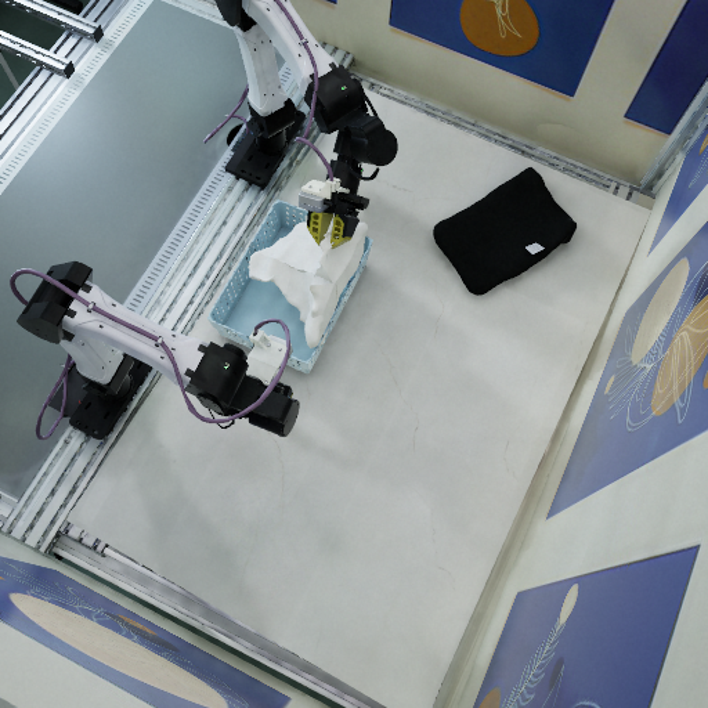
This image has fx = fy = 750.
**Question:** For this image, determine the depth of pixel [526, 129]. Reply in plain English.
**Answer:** Pixel [526, 129] is at a depth of 1.68 metres.

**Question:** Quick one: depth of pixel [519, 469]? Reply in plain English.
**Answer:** The camera sees pixel [519, 469] at a depth of 1.38 metres.

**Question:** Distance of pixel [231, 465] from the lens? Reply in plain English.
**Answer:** Along the camera's viewing axis, pixel [231, 465] is 1.37 metres out.

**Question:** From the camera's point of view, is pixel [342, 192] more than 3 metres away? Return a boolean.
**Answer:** false

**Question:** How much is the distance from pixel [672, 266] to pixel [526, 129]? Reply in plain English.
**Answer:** A string stretched from pixel [672, 266] to pixel [526, 129] would measure 0.65 metres.

